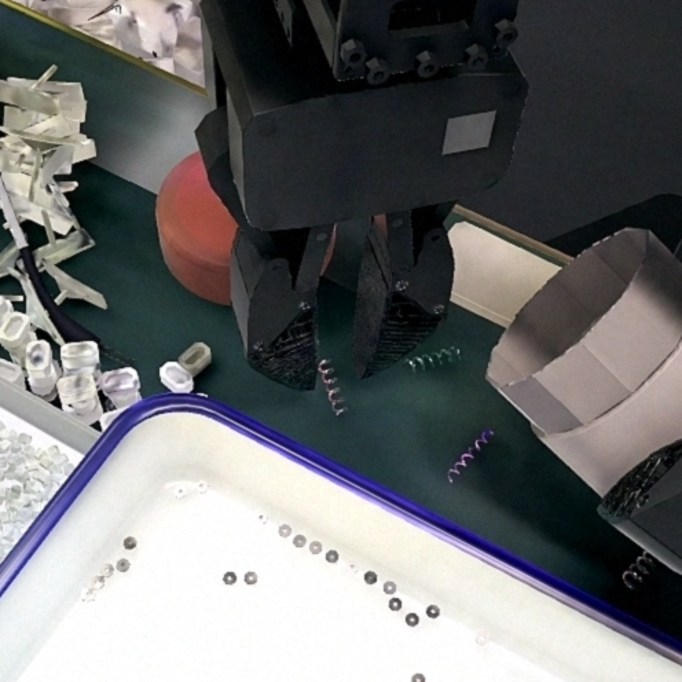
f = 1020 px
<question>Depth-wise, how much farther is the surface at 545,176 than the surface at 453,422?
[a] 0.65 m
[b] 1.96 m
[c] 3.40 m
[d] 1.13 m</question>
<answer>d</answer>
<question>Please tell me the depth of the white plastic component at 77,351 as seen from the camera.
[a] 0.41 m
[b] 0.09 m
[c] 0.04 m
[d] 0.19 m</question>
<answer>a</answer>
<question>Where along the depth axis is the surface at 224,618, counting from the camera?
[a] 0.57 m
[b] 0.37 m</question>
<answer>b</answer>
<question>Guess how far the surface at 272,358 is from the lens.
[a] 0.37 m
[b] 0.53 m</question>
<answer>a</answer>
